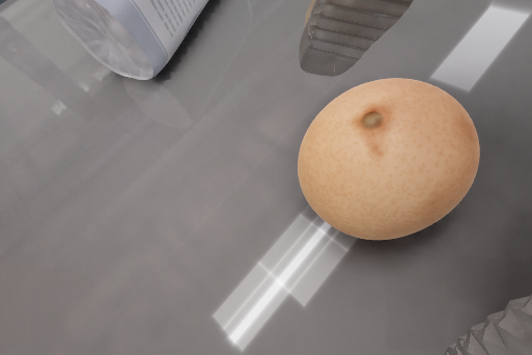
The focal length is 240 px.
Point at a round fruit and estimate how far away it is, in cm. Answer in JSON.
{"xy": [360, 183], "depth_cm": 6.7}
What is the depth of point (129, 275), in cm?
12.3
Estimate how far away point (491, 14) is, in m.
0.146
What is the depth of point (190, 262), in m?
0.120
